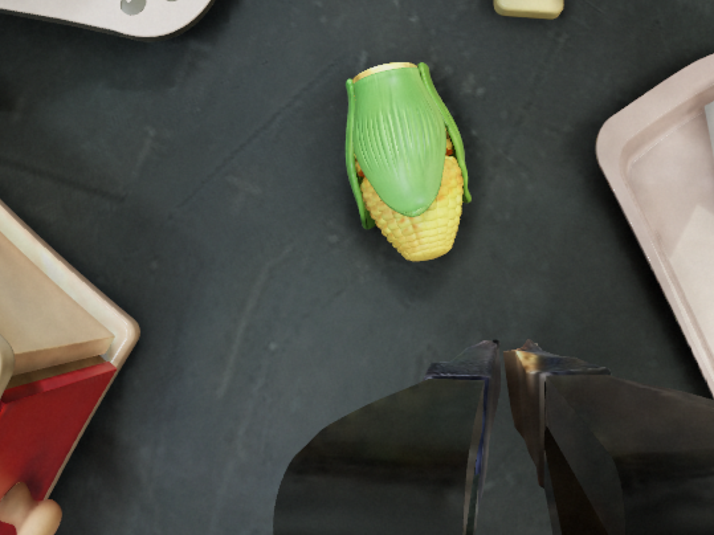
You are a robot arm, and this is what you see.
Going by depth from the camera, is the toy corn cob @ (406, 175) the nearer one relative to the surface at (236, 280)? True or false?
True.
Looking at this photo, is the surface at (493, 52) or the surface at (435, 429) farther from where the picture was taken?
surface at (493, 52)
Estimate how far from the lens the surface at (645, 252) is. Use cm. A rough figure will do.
25
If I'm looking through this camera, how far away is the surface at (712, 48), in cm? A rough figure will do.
26
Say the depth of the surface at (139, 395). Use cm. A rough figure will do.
27
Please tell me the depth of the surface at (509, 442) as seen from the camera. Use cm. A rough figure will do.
26
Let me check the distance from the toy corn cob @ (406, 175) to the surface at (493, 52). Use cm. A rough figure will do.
9
